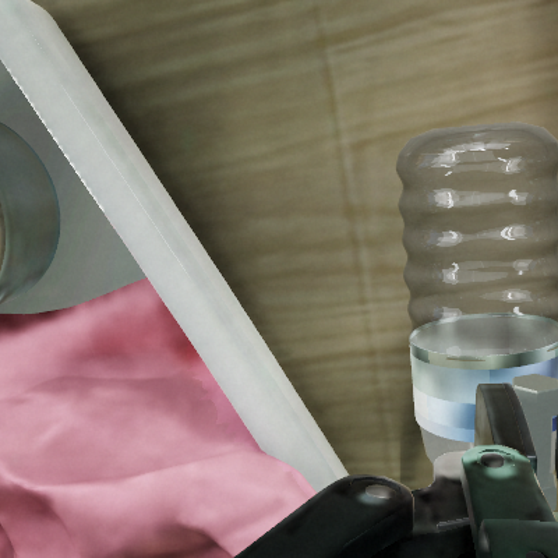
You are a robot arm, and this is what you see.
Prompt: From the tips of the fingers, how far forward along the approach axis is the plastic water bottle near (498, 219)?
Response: Projected onto the approach axis, the distance from the fingertips to the plastic water bottle comes to 0.095 m.

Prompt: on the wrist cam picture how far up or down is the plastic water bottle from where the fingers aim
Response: The up/down offset of the plastic water bottle from the tool axis, in the tool frame, is 0.034 m up.

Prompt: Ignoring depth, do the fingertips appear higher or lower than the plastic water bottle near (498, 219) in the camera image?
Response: The fingertips are lower in the camera image.

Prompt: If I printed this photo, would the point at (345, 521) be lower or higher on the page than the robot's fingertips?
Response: In the photo, the point at (345, 521) appears lower than the robot's fingertips.

